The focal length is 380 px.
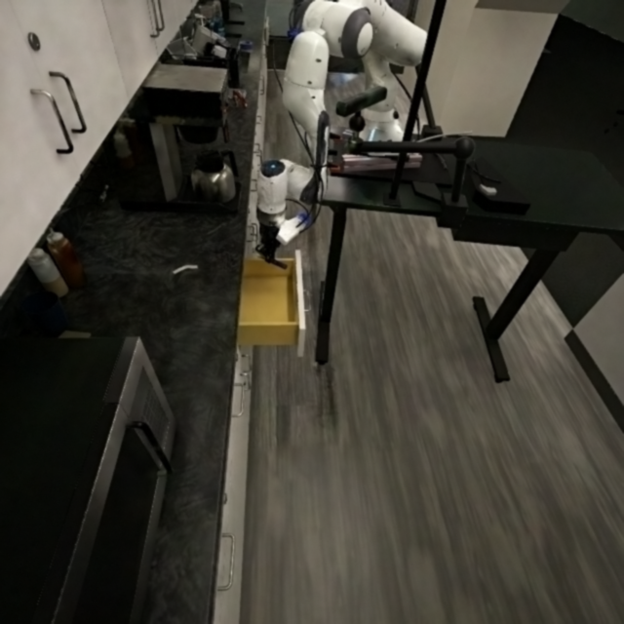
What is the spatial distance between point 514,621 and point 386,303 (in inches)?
63.77

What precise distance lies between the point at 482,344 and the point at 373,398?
79.7 centimetres

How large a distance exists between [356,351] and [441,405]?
53.2cm

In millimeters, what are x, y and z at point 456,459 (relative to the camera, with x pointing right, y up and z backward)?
(685, -699, -1816)

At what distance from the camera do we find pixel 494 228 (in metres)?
1.441

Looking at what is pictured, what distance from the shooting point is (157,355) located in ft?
3.471

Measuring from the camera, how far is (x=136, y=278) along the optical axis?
1252 millimetres

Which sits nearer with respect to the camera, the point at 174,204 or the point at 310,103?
the point at 310,103

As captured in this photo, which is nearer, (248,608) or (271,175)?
(271,175)

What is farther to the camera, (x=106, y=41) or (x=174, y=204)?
(x=174, y=204)

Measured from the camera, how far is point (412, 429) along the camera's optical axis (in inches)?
74.96

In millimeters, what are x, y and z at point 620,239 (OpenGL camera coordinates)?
(1164, 274, -1447)

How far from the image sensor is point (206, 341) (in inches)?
43.31

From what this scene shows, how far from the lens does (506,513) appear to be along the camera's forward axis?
1671 millimetres

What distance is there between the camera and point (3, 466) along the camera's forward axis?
20.27 inches

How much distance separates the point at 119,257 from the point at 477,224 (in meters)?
1.289

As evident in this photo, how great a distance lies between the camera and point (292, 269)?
1507mm
